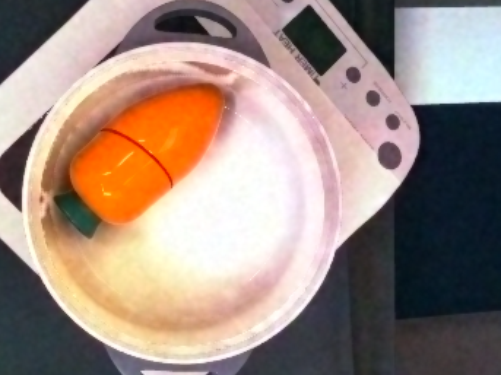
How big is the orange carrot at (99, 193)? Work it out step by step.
Real span ≈ 4.0 cm
Edges: (70, 221), (144, 152)
Apparent span = √((144 − 70)² + (221 − 152)²) = 101 px
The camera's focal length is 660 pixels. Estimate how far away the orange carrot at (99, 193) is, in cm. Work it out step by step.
Distance from the camera = focal length × real span ÷ apparent span = 660 × 4.0 ÷ 101 = 26.1 cm
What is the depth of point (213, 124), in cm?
26.5
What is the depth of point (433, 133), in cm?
48.3
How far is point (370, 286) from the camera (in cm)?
35.4
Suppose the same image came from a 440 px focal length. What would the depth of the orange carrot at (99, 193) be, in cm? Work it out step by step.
Distance from the camera = focal length × real span ÷ apparent span = 440 × 4.0 ÷ 101 = 17.4 cm
